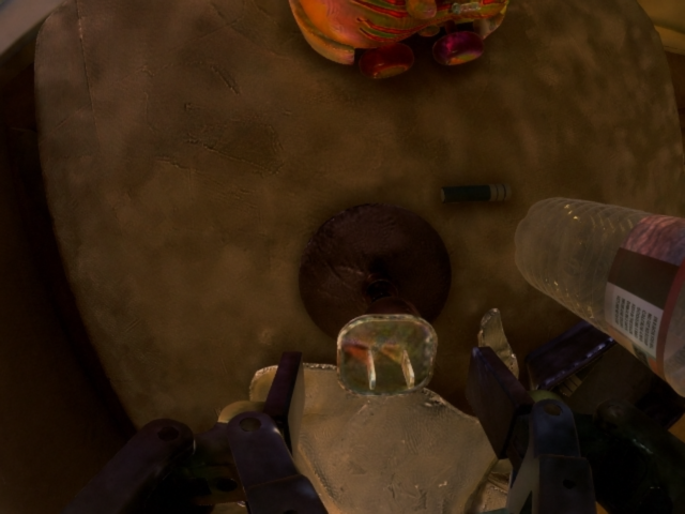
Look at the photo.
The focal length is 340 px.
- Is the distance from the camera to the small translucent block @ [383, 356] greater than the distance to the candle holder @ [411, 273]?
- No
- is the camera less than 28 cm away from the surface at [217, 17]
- Yes
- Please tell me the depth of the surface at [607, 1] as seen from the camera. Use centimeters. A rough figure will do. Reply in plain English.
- It's about 16 cm away.
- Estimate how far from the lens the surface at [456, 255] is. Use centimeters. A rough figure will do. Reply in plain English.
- I'd estimate 21 cm.
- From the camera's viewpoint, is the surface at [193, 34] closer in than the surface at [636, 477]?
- No
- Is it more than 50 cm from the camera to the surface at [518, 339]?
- No
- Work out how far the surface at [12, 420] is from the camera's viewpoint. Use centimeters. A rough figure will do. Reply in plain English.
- 13 cm or so.
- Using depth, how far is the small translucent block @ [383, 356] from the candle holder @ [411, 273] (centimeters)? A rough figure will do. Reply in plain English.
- Best guess: 8 cm.
